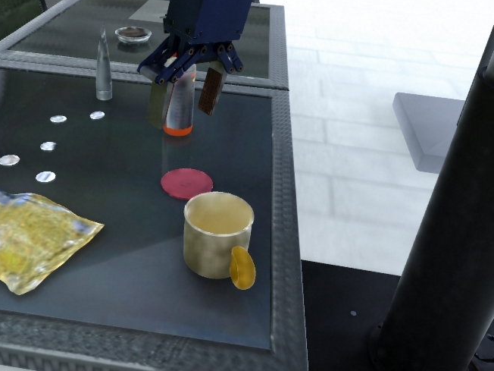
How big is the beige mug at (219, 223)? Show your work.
Actual size ≈ 11.6 cm
Opposite edges: (219, 191), (219, 278)
Apparent size = 278 - 191 = 87 px
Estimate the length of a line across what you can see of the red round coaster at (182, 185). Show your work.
Actual size ≈ 8.8 cm
Opposite edges: (160, 183), (212, 183)
Apparent size = 212 - 160 = 52 px
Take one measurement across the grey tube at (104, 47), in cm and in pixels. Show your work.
Actual size ≈ 14.3 cm
Opposite edges: (104, 23), (104, 91)
Apparent size = 91 - 23 = 68 px
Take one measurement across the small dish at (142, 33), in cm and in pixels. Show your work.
Actual size ≈ 9.8 cm
Opposite edges: (116, 35), (150, 35)
Apparent size = 150 - 116 = 34 px
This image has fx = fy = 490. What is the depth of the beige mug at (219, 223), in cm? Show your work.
Distance from the camera = focal length · actual size / apparent size = 490 · 11.6 / 87 = 65.3 cm
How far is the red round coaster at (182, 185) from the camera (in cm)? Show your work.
Distance from the camera = focal length · actual size / apparent size = 490 · 8.8 / 52 = 82.9 cm
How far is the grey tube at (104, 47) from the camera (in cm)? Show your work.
Distance from the camera = focal length · actual size / apparent size = 490 · 14.3 / 68 = 103.0 cm
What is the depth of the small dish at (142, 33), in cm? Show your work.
Distance from the camera = focal length · actual size / apparent size = 490 · 9.8 / 34 = 141.2 cm
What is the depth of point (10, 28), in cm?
171.5
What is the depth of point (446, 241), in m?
0.77
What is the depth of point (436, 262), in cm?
79.5
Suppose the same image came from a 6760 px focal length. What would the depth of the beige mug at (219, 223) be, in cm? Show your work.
Distance from the camera = focal length · actual size / apparent size = 6760 · 11.6 / 87 = 901.3 cm
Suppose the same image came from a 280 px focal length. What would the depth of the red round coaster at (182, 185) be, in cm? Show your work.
Distance from the camera = focal length · actual size / apparent size = 280 · 8.8 / 52 = 47.4 cm
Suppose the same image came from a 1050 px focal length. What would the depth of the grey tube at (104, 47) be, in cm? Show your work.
Distance from the camera = focal length · actual size / apparent size = 1050 · 14.3 / 68 = 220.8 cm
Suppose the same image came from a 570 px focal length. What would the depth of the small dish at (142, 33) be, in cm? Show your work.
Distance from the camera = focal length · actual size / apparent size = 570 · 9.8 / 34 = 164.3 cm
